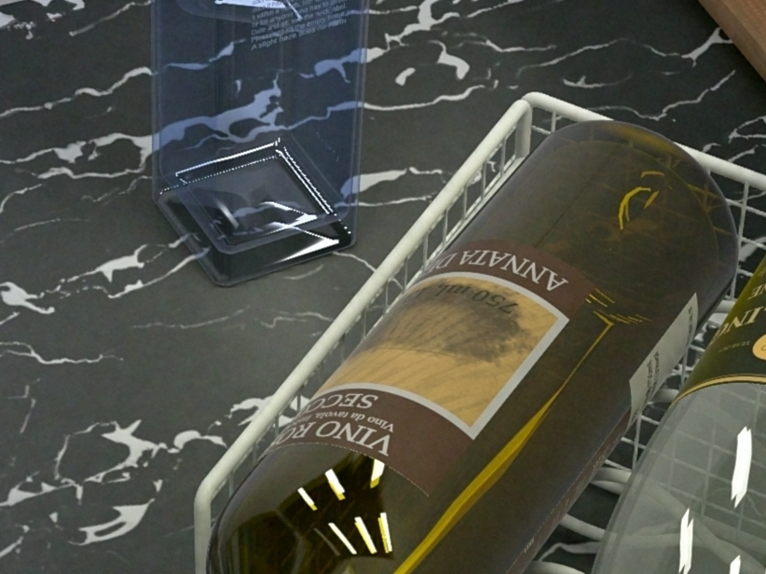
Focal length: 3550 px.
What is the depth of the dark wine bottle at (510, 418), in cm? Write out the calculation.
Real size ≈ 7.3 cm
Opposite edges: (388, 311), (586, 486)
Apparent size = √((586 − 388)² + (486 − 311)²) = 264 px
Depth = focal length × real size ÷ apparent size = 3550 × 7.3 ÷ 264 = 98.2 cm
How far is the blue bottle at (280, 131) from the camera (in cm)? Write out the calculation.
Real size ≈ 7.7 cm
Opposite edges: (152, 131), (362, 131)
Apparent size = 362 − 152 = 210 px
Depth = focal length × real size ÷ apparent size = 3550 × 7.7 ÷ 210 = 130.2 cm
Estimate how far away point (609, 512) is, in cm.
116.5
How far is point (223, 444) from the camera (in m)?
1.18
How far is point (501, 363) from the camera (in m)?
0.95
